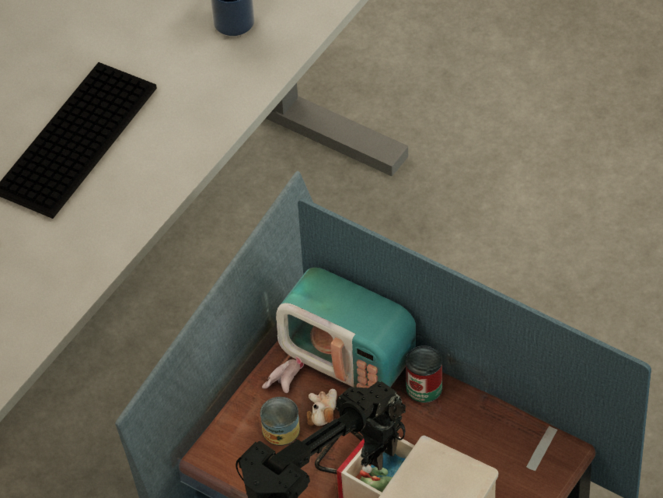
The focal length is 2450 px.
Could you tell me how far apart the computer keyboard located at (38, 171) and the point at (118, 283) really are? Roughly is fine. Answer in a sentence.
It comes to 0.3m.

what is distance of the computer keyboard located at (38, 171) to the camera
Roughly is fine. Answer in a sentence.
The computer keyboard located at (38, 171) sits about 4.5m away.

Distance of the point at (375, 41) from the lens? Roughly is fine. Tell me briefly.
About 5.7m.

